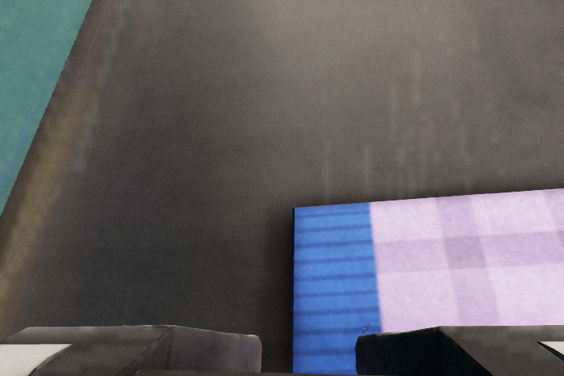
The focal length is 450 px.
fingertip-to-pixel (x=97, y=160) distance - 15.4 centimetres.
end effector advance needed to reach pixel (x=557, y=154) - 5.7 centimetres.
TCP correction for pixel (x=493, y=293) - 6.7 centimetres to the right; 1.3 centimetres up.
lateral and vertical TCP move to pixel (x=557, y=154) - 11.2 centimetres to the right; 6.5 centimetres up.
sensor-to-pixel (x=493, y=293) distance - 16.2 centimetres.
